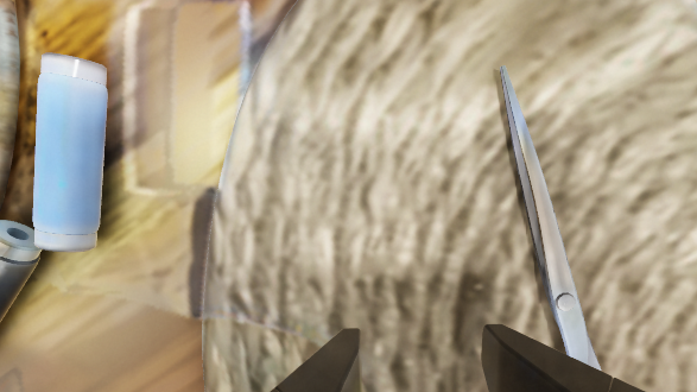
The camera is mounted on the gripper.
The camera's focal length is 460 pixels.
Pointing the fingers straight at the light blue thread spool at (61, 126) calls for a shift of 3.8 in left and 1.9 in up.
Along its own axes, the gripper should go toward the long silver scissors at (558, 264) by 1.6 in right and 0.5 in up.
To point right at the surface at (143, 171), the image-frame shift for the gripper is up.
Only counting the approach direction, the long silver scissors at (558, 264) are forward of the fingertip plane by 1.0 in.
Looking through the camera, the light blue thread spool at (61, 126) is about 5.0 in away.
